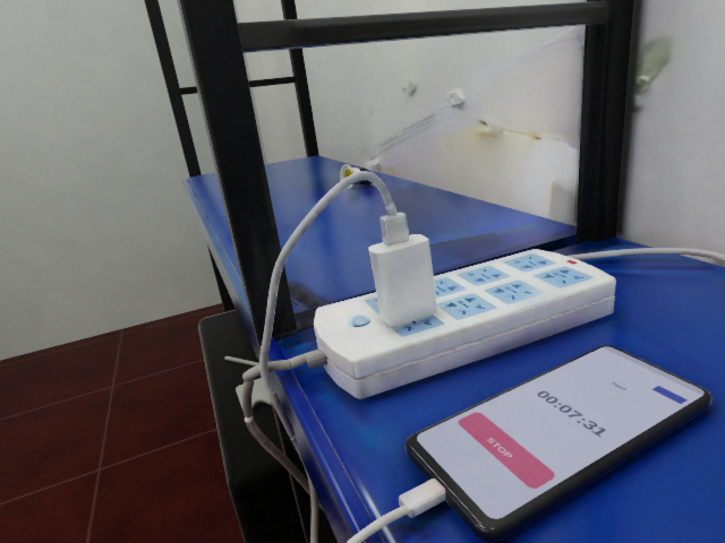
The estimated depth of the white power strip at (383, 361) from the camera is 309mm.
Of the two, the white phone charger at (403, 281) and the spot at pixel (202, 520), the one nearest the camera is the white phone charger at (403, 281).
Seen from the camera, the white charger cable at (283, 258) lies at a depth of 299mm.
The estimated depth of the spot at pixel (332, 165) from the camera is 1316mm.
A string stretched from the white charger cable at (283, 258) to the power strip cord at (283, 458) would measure 223mm.
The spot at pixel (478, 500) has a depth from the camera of 218mm.
